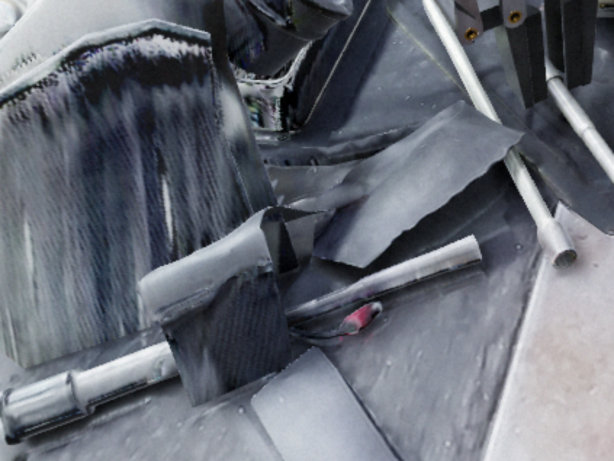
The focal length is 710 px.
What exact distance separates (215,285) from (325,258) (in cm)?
7.0

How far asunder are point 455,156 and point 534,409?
11.7 cm

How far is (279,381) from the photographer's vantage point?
1.017 ft

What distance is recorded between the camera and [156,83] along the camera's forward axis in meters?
0.259

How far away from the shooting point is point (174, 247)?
0.318 m

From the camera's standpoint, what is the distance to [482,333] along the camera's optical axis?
302mm

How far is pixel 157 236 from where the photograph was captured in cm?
31.2

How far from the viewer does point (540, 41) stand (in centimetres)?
29.6

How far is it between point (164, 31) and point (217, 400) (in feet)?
0.520

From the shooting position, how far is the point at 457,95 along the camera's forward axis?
0.382 m

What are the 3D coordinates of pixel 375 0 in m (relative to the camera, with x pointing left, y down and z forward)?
(-0.045, -0.150, 0.450)

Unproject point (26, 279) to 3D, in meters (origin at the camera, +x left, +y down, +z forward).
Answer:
(0.110, 0.018, 0.319)

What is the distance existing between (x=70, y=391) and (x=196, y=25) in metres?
0.163

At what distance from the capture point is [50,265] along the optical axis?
315 millimetres
